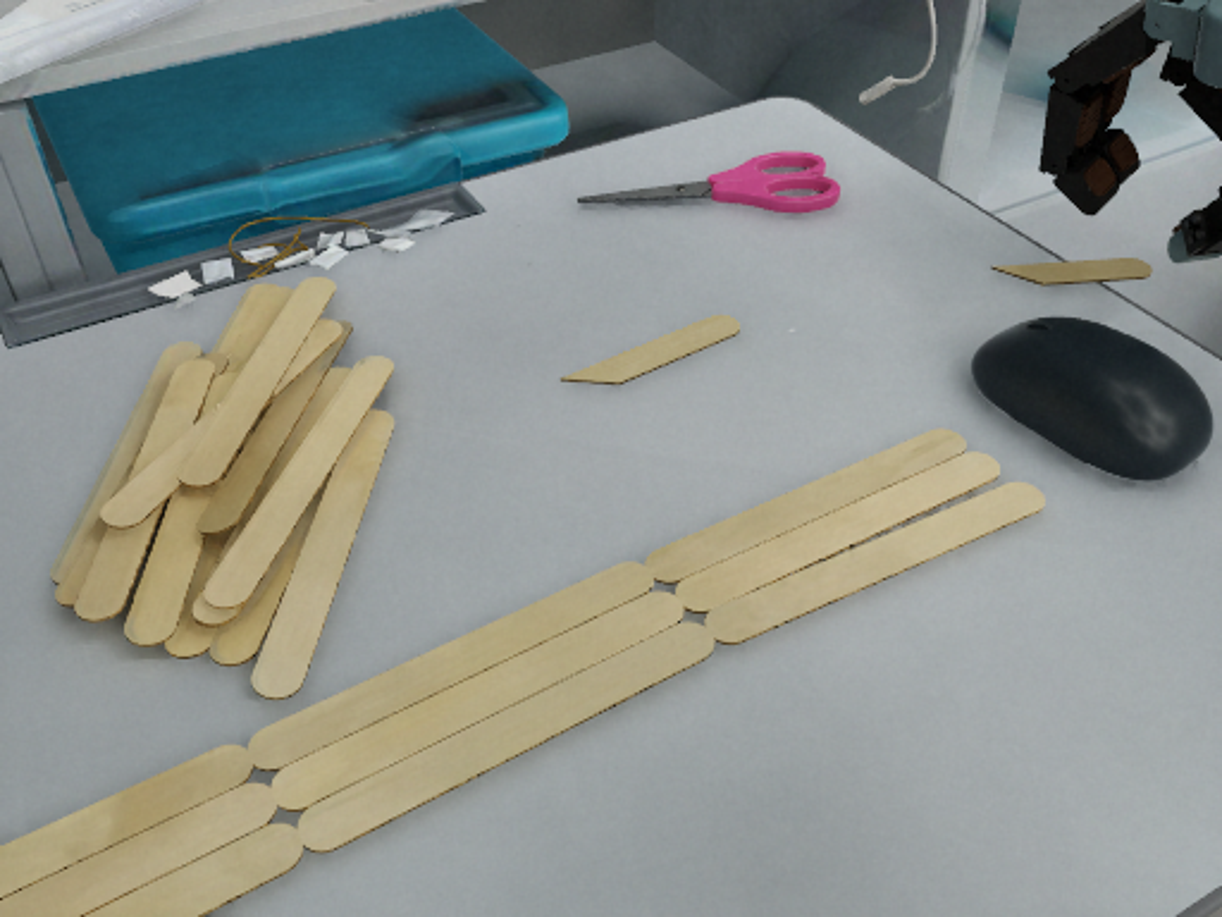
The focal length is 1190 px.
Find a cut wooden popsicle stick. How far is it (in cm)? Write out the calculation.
Location: (1108, 273)
Edges: (1012, 276), (1152, 267)
Size in pixels = √((1152 − 1012)² + (276 − 267)²) = 140 px
Real size ≈ 7.0 cm
Distance from the camera = focal length × real size / size in pixels = 1190 × 7.0 / 140 = 59.5 cm
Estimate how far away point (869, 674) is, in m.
0.405
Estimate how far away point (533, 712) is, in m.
0.391
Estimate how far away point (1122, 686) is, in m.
0.400
